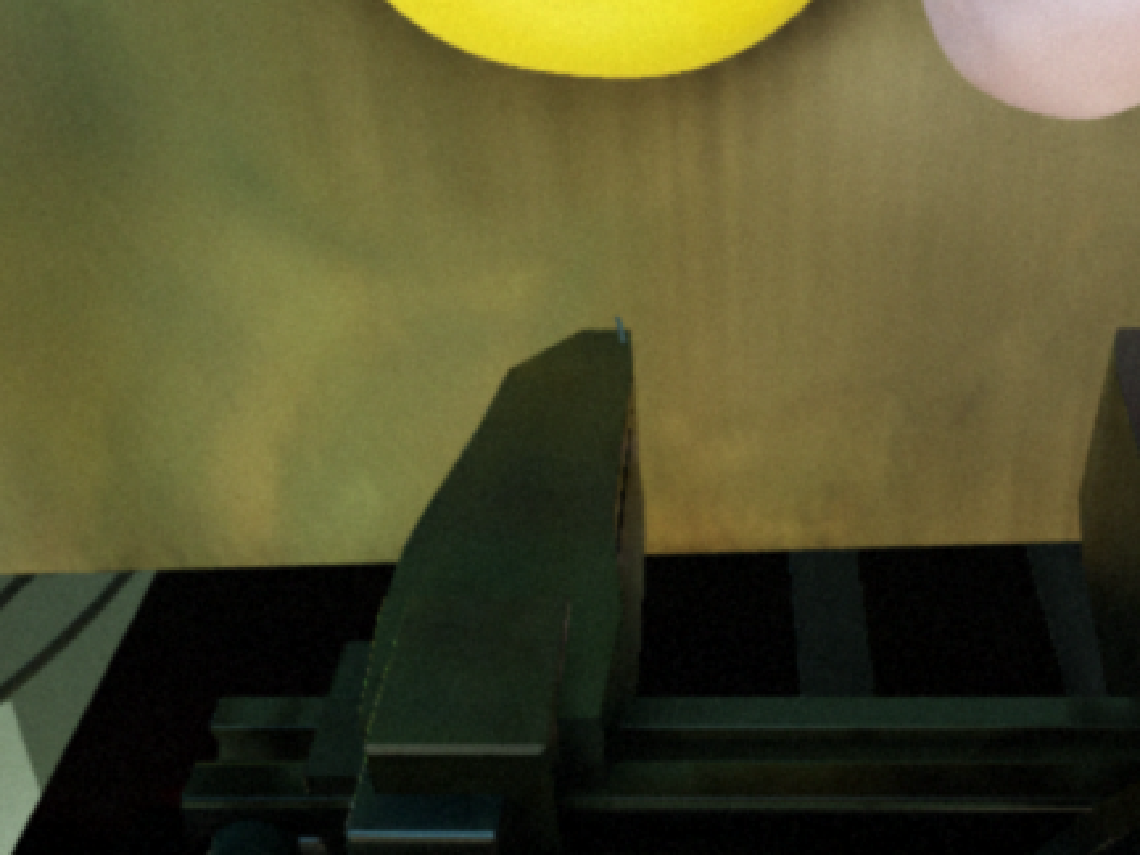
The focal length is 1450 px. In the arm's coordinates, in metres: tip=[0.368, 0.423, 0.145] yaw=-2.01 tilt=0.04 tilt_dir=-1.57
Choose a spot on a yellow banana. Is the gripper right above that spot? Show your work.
Yellow banana: pixel (605, 9)
Where the gripper would land: (823, 166)
Gap right in the image ≈ -0.025 m
Gap up in the image ≈ 0.029 m
Image right, in the arm's axes = (cos(yaw), sin(yaw)) = (cos(-2.01), sin(-2.01)) = (-0.425, -0.905)
Image up, in the arm's axes = (-sin(yaw), cos(yaw)) = (0.905, -0.425)
Move = gap right * image right + gap up * image up = -0.025 * (-0.425, -0.905) + 0.029 * (0.905, -0.425) = (0.037, 0.010) m
New position = tip + move = (0.368, 0.423) + (0.037, 0.010) = (0.405, 0.433) m
Distance to move = sqrt(0.037^2 + 0.010^2) = 0.038 m
Lined up (within 0.02 m)? 0.038 >= 0.02, so no
